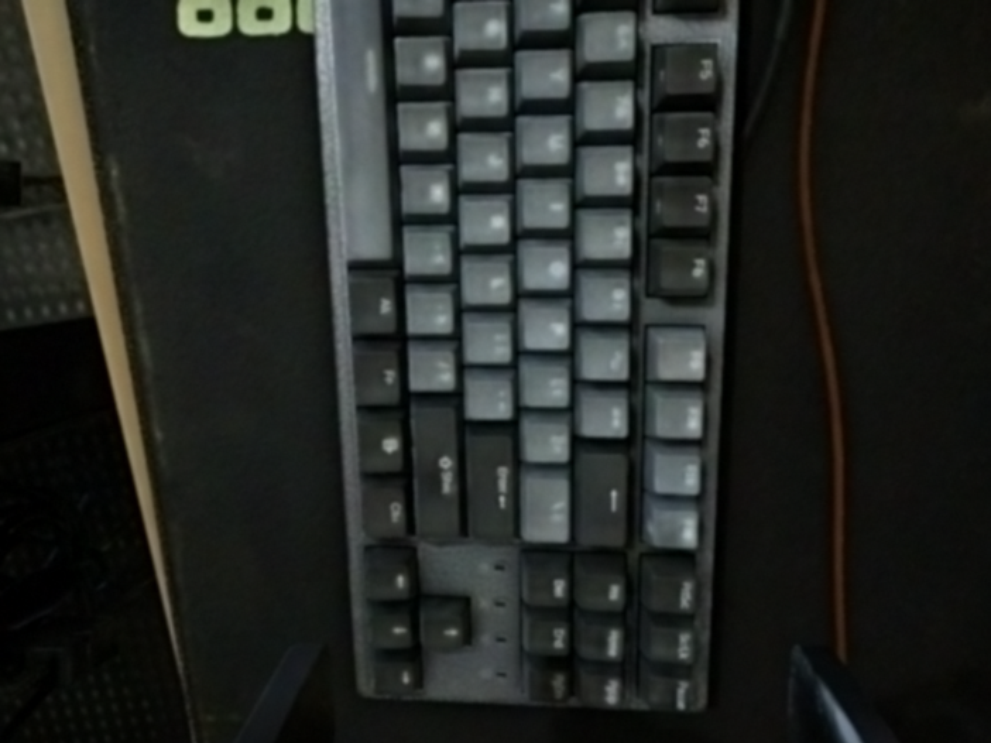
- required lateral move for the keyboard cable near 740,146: right
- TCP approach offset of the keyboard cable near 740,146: 128 millimetres
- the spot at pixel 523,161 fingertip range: 147 millimetres
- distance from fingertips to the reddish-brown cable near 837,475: 167 millimetres
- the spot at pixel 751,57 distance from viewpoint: 249 millimetres
